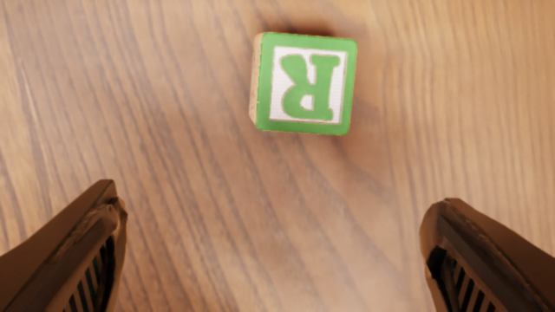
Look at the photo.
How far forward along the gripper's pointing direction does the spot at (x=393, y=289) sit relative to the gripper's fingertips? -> It's 2.3 in.
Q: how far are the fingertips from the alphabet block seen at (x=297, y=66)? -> approx 2.5 in
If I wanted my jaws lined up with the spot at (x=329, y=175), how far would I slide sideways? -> Maybe 0.8 in right.
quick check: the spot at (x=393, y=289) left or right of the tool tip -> Right, no doubt.
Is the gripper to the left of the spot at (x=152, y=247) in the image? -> No
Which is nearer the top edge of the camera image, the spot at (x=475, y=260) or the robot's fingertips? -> The robot's fingertips are nearer the top of the camera image than the spot at (x=475, y=260).
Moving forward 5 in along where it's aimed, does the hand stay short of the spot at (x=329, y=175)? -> No
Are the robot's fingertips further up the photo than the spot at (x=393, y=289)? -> Yes.
